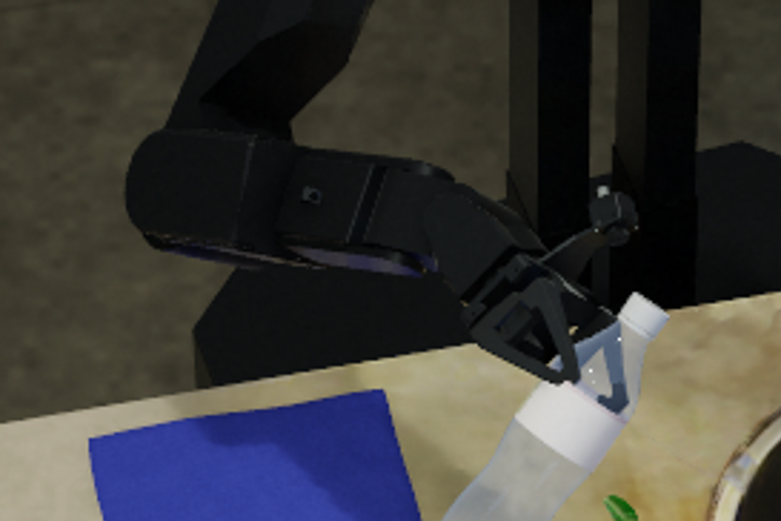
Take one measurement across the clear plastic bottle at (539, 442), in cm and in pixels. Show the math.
True span ≈ 6.9 cm
Edges: (509, 421), (589, 477)
Span in the image = √((589 − 509)² + (477 − 421)²) = 98 px
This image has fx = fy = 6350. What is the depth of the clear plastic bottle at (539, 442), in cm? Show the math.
Depth = focal length × true span / span in the image = 6350 × 6.9 / 98 = 447.1 cm
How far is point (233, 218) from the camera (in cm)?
469.9
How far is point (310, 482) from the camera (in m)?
4.85
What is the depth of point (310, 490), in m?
4.85
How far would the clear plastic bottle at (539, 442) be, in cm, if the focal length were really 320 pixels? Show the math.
Depth = focal length × true span / span in the image = 320 × 6.9 / 98 = 22.5 cm
